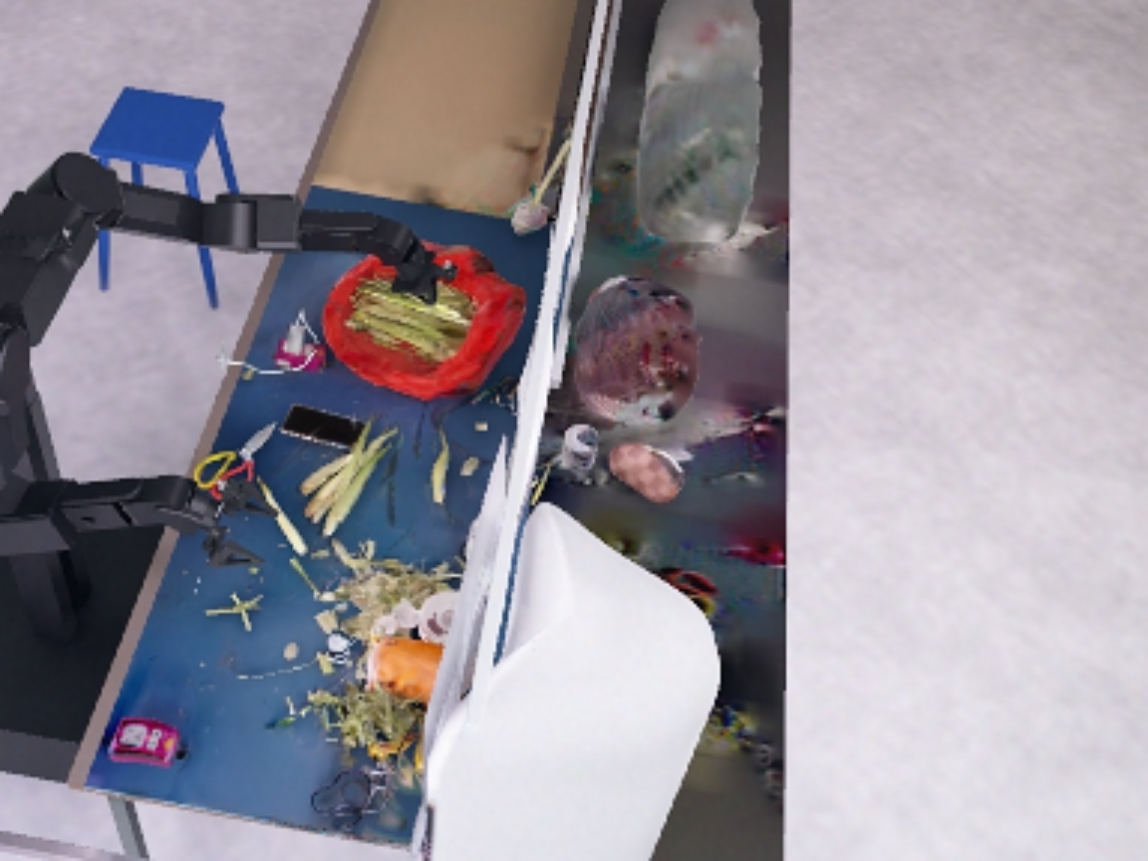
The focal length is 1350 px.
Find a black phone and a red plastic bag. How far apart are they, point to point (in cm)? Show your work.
Black phone: pixel (348, 431), depth ≈ 267.3 cm
Red plastic bag: pixel (470, 360), depth ≈ 269.8 cm
Difference in the image plane ≈ 28.3 cm
Depth difference = 269.8 − 267.3 = 2.5 cm
Distance = √(difference in the image plane² + depth difference²) = √(28.3² + 2.5²) = 28.4 cm
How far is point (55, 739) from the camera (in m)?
2.824
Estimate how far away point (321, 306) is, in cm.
291.5
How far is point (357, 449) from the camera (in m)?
2.627
